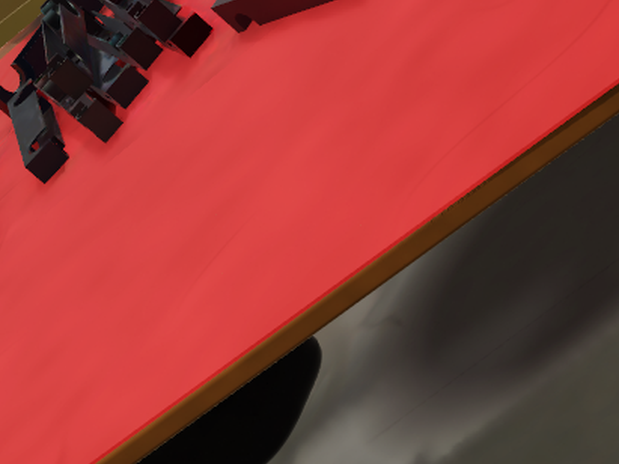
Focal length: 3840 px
Prompt: Using depth, how far is the spot at 42,440 from the spot at 47,217?
Response: 0.39 metres

Prompt: From this vantage point, how far off is the spot at 133,290?
Response: Its depth is about 2.64 metres.

Prompt: What's the range from the camera to the spot at 42,440?
Response: Roughly 2.57 metres.

